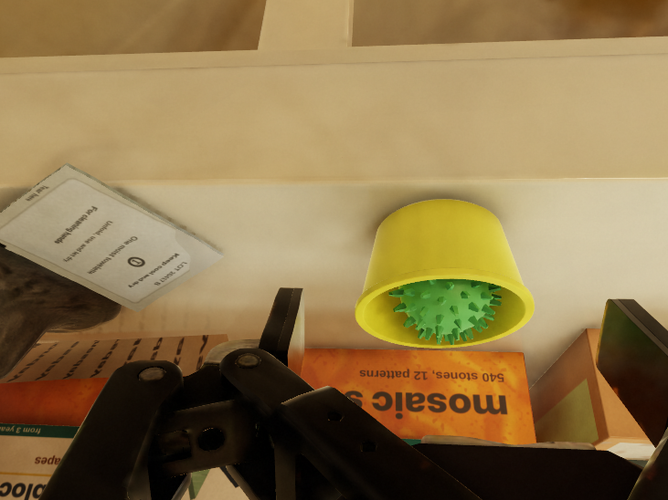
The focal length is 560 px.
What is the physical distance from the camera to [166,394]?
0.346ft

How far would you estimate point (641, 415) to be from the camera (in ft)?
0.444

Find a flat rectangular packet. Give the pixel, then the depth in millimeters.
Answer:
[51,225], 207 millimeters

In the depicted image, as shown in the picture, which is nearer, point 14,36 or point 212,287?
point 212,287

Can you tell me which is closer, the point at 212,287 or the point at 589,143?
the point at 589,143

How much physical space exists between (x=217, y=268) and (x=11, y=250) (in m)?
0.080

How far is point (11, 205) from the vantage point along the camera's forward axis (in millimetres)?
199

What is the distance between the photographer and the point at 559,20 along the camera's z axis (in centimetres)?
56.2

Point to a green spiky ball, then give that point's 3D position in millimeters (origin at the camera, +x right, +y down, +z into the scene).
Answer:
(443, 317), at (36, 23, 187)

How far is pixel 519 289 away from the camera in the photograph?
0.572 ft

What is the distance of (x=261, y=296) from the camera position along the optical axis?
0.871 feet

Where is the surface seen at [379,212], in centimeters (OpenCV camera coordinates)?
(1.7, -1.4, 20.4)

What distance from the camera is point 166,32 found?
0.598 m

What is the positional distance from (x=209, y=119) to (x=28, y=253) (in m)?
0.089

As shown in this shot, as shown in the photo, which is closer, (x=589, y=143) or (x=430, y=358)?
(x=589, y=143)

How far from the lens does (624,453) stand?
268 millimetres

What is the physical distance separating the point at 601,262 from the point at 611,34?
450mm

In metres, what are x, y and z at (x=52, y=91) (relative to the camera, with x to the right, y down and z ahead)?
(-0.114, -0.064, 0.227)

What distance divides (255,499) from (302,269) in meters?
0.136
